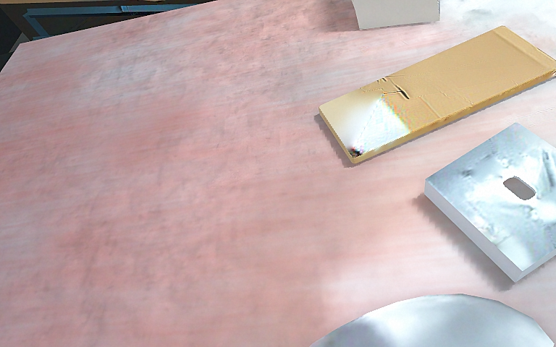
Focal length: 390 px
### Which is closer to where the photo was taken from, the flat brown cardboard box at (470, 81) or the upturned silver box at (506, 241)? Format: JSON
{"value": "upturned silver box"}

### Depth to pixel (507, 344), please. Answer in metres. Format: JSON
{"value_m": 0.329}

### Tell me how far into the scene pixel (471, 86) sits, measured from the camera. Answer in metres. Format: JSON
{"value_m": 0.517}

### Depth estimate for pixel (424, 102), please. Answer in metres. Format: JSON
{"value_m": 0.522}

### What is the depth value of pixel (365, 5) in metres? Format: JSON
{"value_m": 0.634}

